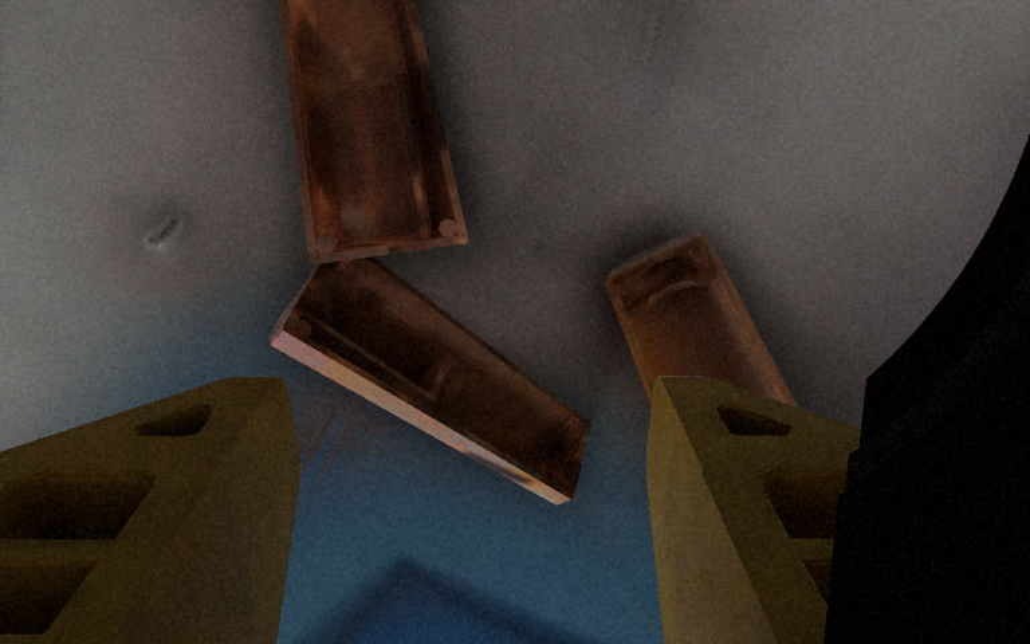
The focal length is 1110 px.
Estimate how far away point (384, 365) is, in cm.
15.2
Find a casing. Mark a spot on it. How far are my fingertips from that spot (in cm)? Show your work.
Where the fingertips would meet: pixel (471, 418), depth ~ 10.9 cm
Casing: pixel (538, 439), depth ~ 16.8 cm
Forward = object depth - fingertip depth = 16.8 - 10.9 = 5.9 cm
Right of the fingertips ~ 0.8 cm
Down from the fingertips ~ 0.8 cm
Distance = sqrt(forward**2 + right**2 + down**2) = sqrt(5.9**2 + 0.8**2 + 0.8**2) = 6.0 cm
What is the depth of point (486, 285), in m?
0.163
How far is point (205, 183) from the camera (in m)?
0.158
